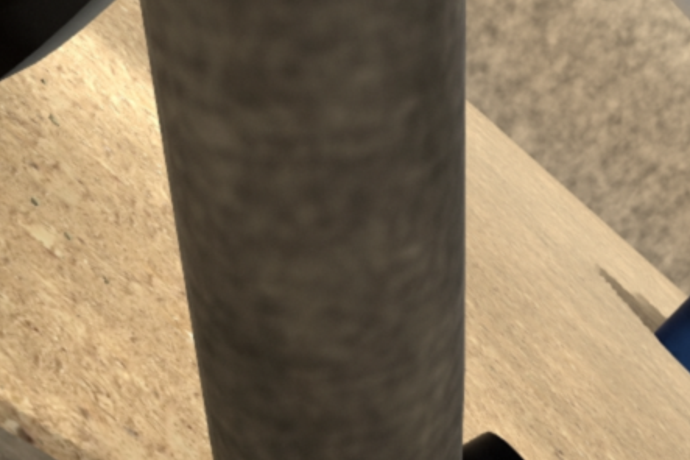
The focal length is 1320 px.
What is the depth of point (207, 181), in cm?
6.0
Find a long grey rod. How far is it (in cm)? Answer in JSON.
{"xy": [359, 52], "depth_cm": 5.5}
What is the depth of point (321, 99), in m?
0.056
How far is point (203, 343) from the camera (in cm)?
6.9
